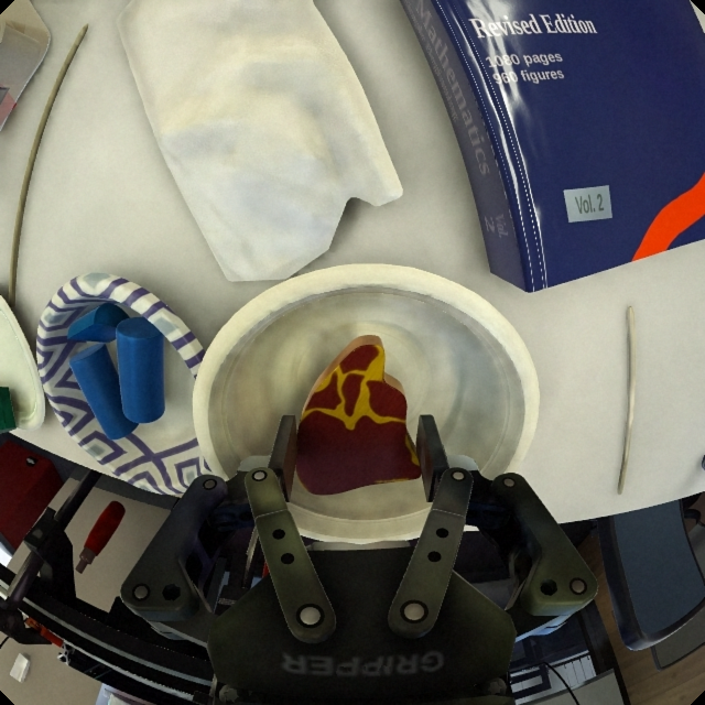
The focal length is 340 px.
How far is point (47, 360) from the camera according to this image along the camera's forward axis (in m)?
0.15

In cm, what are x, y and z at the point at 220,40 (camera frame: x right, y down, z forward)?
(-6.2, -14.8, 10.2)

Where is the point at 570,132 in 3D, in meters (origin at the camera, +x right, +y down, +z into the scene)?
(0.086, -0.087, 0.094)

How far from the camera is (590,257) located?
0.12 metres

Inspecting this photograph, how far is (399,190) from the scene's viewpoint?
0.11 m

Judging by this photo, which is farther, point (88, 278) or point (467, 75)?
point (88, 278)

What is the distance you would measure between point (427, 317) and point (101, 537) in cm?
39.6

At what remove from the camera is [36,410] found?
197mm

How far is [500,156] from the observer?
0.334ft

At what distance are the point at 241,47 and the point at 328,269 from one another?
121 mm

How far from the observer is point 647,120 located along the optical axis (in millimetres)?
84

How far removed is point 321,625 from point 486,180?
0.16 meters

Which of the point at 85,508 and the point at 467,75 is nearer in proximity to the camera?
the point at 467,75

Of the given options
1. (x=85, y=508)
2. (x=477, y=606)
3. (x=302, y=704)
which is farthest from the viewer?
(x=85, y=508)

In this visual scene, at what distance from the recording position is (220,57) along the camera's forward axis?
10.5 cm

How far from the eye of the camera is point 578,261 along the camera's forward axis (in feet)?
0.38

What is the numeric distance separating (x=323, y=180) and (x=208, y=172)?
0.186 ft
